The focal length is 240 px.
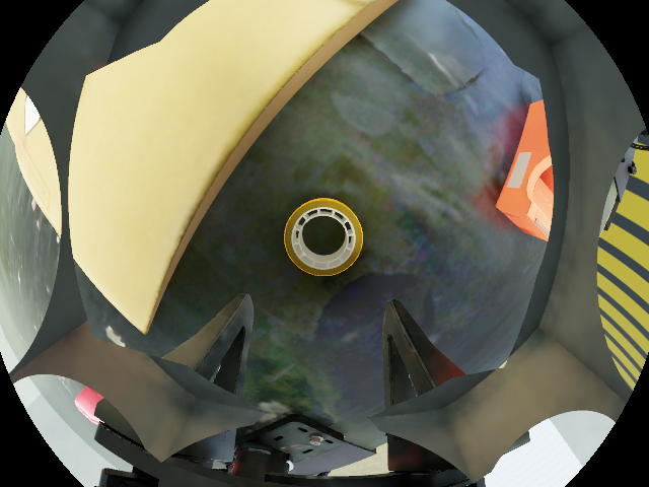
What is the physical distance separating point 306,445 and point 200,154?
0.272m

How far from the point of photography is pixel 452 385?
0.042ft

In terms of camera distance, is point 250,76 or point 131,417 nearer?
point 131,417

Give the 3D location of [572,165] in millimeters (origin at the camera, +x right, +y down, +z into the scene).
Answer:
(16, -5, 9)

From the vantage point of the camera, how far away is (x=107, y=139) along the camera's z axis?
100 millimetres

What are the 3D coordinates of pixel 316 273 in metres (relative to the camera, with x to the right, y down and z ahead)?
(-0.004, 0.017, 0.131)

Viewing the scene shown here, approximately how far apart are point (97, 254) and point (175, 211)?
4.16 inches

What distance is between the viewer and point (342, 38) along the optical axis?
96 millimetres

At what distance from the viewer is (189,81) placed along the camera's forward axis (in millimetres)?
92

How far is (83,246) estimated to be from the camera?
12.9 centimetres

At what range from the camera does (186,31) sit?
80 millimetres

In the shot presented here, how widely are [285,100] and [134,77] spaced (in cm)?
10.4

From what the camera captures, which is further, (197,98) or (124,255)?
(124,255)

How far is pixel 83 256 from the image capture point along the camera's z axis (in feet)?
0.436

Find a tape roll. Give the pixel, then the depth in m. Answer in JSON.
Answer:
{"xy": [348, 258], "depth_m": 0.128}

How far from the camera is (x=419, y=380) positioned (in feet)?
0.195

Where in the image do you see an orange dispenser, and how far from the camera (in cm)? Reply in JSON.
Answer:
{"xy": [537, 147], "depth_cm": 9.9}

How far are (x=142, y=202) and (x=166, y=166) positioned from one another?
31mm

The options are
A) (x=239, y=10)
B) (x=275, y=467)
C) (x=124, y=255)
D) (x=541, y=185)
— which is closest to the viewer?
(x=239, y=10)
